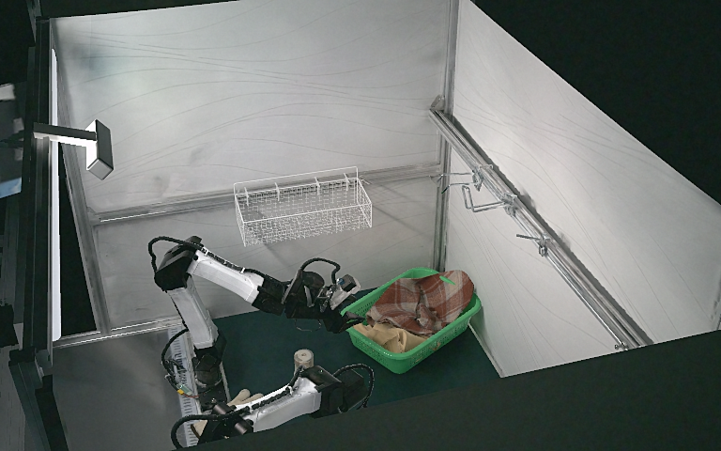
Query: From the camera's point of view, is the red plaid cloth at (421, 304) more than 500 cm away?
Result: No.
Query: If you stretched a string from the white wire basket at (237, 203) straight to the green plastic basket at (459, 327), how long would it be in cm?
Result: 72 cm.
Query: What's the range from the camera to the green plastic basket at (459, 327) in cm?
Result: 246 cm.
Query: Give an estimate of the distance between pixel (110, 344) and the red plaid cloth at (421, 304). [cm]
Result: 90 cm.
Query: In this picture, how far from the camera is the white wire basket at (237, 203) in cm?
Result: 235 cm.
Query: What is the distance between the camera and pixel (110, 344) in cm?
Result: 246 cm.
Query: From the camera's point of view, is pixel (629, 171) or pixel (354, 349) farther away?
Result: Pixel (354, 349).
